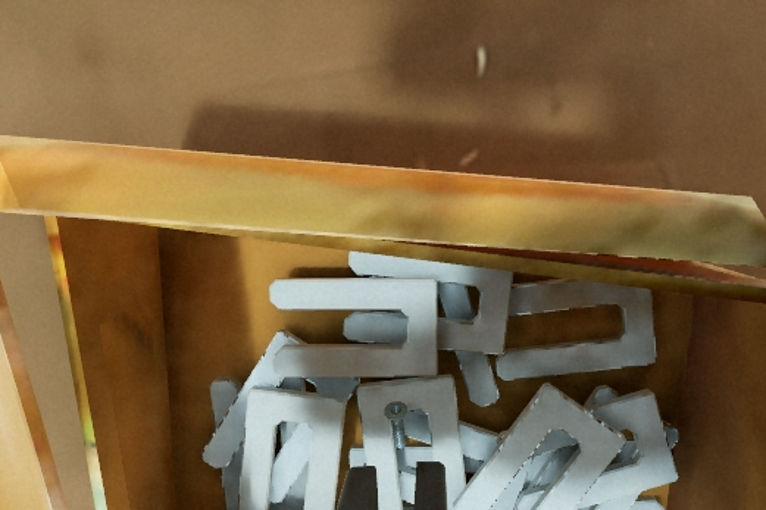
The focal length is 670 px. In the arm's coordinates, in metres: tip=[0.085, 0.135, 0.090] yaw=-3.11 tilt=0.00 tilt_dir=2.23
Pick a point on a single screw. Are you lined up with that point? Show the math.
Single screw: pixel (397, 422)
Going straight down, the gripper lands at: (406, 424)
Error right in the image ~ -0.002 m
Error up in the image ~ 0.004 m
Image right, in the arm's axes = (cos(yaw), sin(yaw)) = (cos(-3.11), sin(-3.11)) = (-1.000, -0.032)
Image up, in the arm's axes = (-sin(yaw), cos(yaw)) = (0.032, -1.000)
Move = error right * image right + error up * image up = -0.002 * (-1.000, -0.032) + 0.004 * (0.032, -1.000) = (0.002, -0.004) m
Target = tip + move = (0.085, 0.135) + (0.002, -0.004) = (0.087, 0.131) m
Length of the move = sqrt(0.002**2 + (-0.004)**2) = 0.004 m
Lined up (within 0.02 m)? 0.004 < 0.02, so yes
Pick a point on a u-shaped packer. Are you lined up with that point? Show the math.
U-shaped packer: pixel (555, 404)
Going straight down, the gripper lands at: (406, 424)
Error right in the image ~ 0.045 m
Error up in the image ~ 0.009 m
Image right, in the arm's axes = (cos(yaw), sin(yaw)) = (cos(-3.11), sin(-3.11)) = (-1.000, -0.032)
Image up, in the arm's axes = (-sin(yaw), cos(yaw)) = (0.032, -1.000)
Move = error right * image right + error up * image up = 0.045 * (-1.000, -0.032) + 0.009 * (0.032, -1.000) = (-0.045, -0.010) m
Target = tip + move = (0.085, 0.135) + (-0.045, -0.010) = (0.040, 0.125) m
Length of the move = sqrt((-0.045)**2 + (-0.010)**2) = 0.046 m
Lined up (within 0.02 m)? 0.046 >= 0.02, so no
